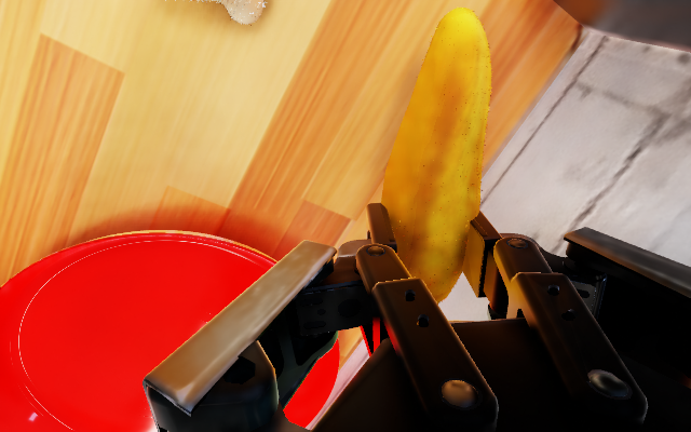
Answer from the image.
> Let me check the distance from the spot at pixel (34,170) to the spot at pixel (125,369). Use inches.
4.8 inches.
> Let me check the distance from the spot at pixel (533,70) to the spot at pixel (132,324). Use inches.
9.5 inches.
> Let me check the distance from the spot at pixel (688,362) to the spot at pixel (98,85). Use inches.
8.4 inches.
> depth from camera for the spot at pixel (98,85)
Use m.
0.172 meters.
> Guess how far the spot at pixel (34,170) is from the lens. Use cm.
18.2 centimeters.
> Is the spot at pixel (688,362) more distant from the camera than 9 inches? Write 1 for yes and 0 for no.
0
